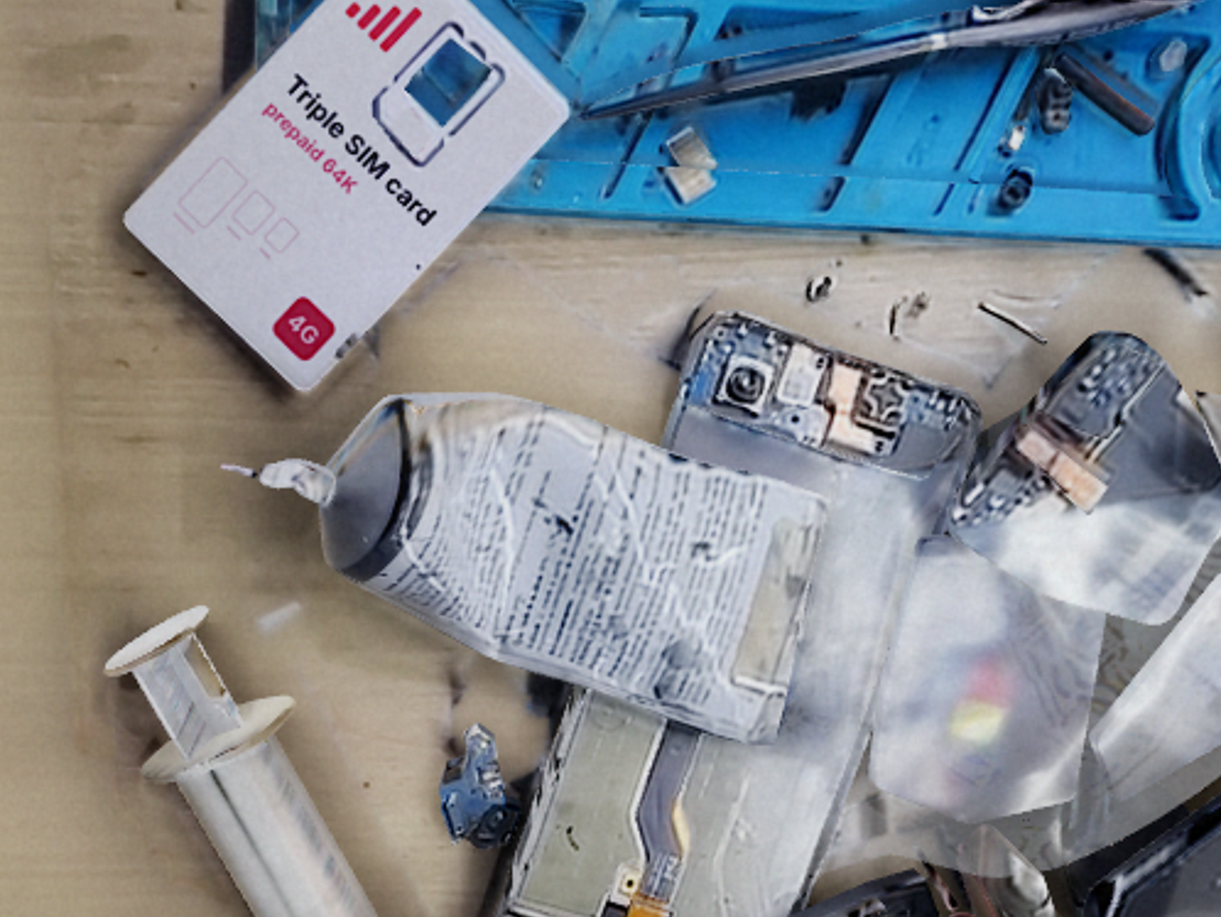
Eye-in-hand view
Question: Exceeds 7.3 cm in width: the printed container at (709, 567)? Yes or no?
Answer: No

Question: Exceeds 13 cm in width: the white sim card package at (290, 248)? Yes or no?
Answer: No

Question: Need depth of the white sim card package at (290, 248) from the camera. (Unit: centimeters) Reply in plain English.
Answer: The distance from the camera to the white sim card package at (290, 248) is 20.2 cm.

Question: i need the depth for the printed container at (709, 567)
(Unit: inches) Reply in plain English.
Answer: The estimated depth of the printed container at (709, 567) from the camera is 7.9 in.

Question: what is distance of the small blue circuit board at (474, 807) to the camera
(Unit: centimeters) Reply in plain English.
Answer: The distance from the camera to the small blue circuit board at (474, 807) is 21.8 cm.

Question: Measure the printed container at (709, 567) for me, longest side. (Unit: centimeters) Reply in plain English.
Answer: The physical length of the printed container at (709, 567) comes to roughly 11.8 cm.

